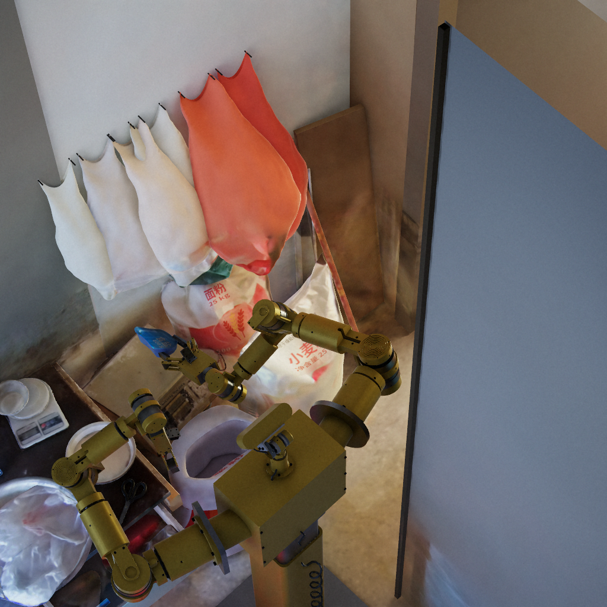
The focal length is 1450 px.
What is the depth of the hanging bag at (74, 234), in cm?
398.8
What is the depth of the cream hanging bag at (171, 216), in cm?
426.6
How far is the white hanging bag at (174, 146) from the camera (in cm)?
416.9
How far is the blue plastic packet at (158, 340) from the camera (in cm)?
457.3
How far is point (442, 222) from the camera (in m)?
2.992
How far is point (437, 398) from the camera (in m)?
3.534
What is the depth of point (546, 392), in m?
3.043
